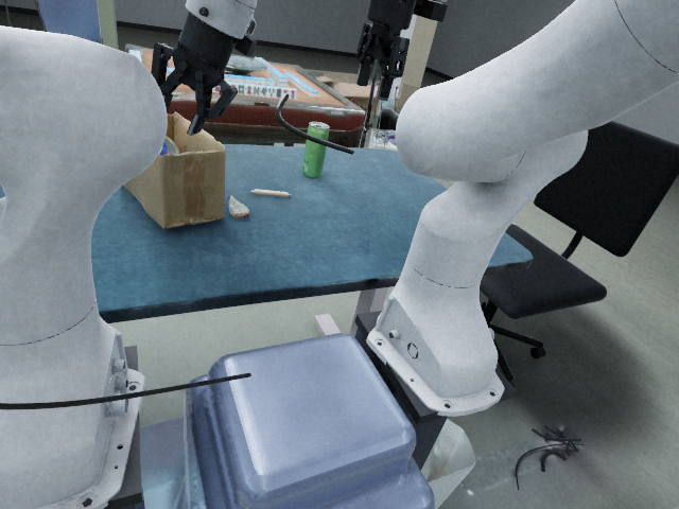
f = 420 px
how far the green can at (316, 154) from pixel (281, 220)
Report lengths in inches. Round it.
Answer: 11 inches
Along the viewing direction, how far away is the green can at (316, 154) (inches)? Round it.
Answer: 45 inches
Please determine how far apart pixel (41, 95) and pixel (576, 227) are. Report lengths in inches. Round it.
Answer: 70 inches
Can you tell how far pixel (563, 432) is from the camera (inches)? Round it.
Answer: 61 inches
I need to know if pixel (41, 95) is closer than 5 inches to the camera. Reply YES or NO.
Answer: NO
What's the straight distance from pixel (247, 165) over to pixel (563, 432) (inches)? Round it.
Answer: 57 inches
Which is nearest the camera out of pixel (123, 174) and pixel (247, 165)?
Answer: Pixel (123, 174)
